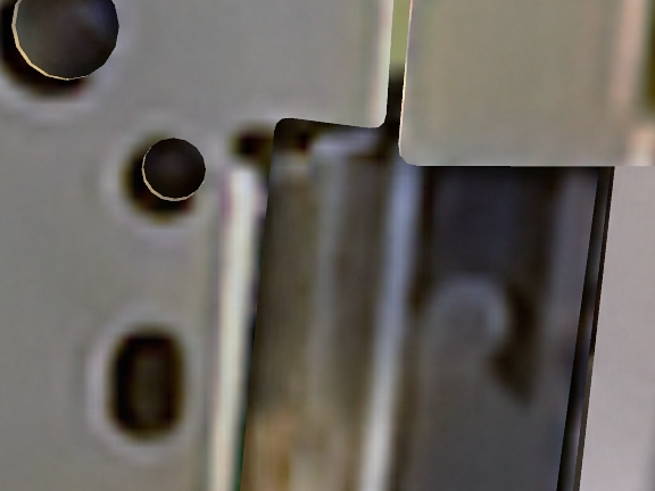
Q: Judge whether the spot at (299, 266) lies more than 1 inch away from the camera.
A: Yes.
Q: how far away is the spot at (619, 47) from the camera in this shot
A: 0.069 meters, roughly.
